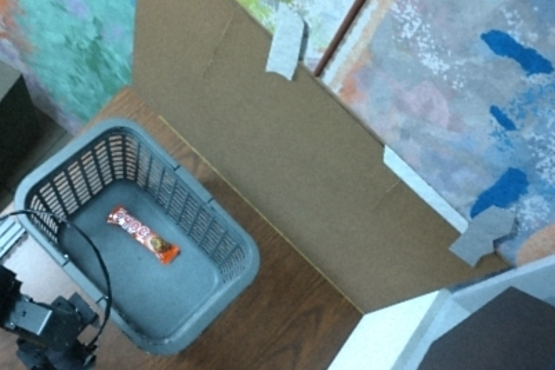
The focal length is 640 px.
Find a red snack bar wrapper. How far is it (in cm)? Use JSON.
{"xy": [155, 246], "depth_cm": 145.5}
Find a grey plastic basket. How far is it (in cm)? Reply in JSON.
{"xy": [185, 283], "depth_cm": 146.3}
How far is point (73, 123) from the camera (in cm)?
219.0
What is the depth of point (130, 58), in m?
1.477
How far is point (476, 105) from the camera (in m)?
0.791
